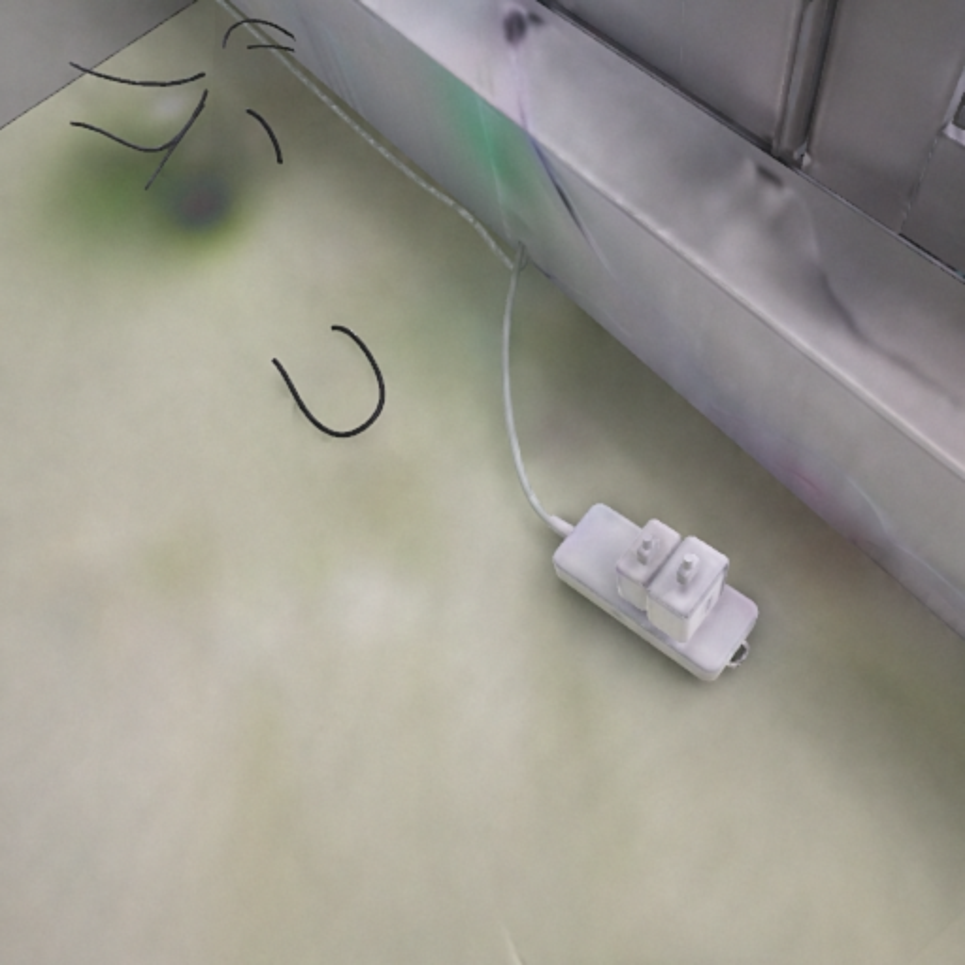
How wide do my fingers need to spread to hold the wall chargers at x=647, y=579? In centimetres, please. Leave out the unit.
5.7
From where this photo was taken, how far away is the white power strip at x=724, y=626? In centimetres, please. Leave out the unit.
47.4
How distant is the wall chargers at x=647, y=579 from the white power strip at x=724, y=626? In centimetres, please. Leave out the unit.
6.6
